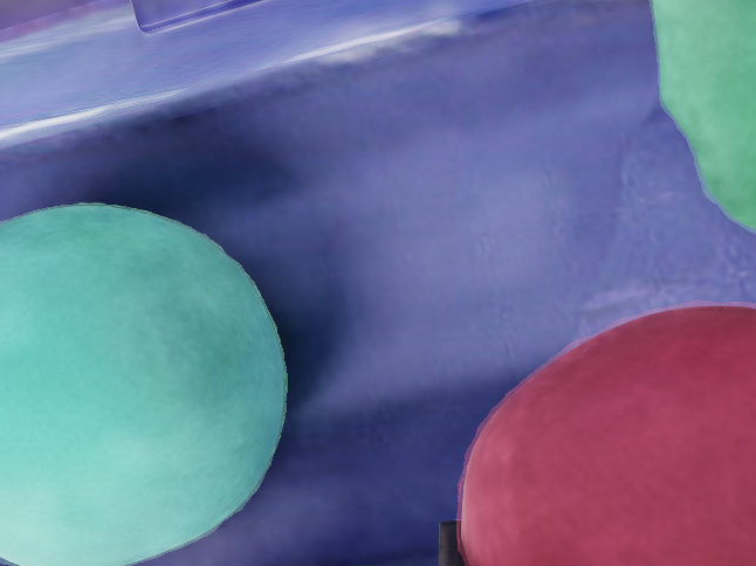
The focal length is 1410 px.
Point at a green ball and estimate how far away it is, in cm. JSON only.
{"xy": [110, 378], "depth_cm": 22.5}
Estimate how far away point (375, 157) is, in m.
0.262
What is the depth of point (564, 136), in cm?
25.3
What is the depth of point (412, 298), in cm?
26.6
